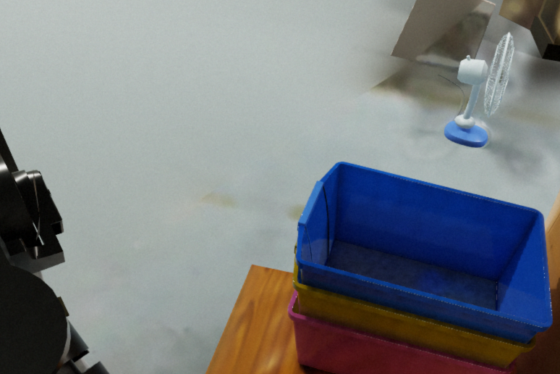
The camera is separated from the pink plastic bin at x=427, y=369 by 714 mm.
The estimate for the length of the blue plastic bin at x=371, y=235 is 330 mm.
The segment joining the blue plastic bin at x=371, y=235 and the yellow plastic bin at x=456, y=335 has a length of 245 mm.
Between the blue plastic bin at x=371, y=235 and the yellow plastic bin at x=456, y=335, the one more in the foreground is the yellow plastic bin.
